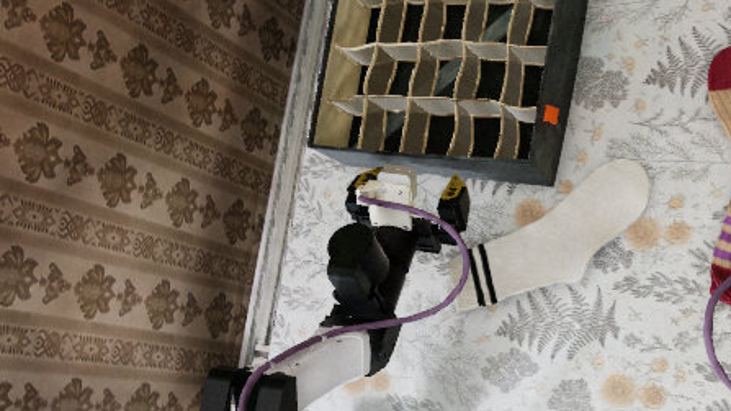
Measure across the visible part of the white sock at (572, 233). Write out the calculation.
True span ≈ 28.6 cm
Edge pixels: (456, 307), (648, 185)
Span in pixels = √((648 - 456)² + (307 - 185)²) = 227 px
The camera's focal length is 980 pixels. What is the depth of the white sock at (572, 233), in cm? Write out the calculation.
Distance = focal length · true span / span in pixels = 980 · 28.6 / 227 = 123.5 cm
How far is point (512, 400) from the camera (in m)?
1.256
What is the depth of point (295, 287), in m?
1.427
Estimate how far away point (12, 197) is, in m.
1.085
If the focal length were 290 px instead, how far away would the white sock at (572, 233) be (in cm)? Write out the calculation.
Distance = focal length · true span / span in pixels = 290 · 28.6 / 227 = 36.5 cm
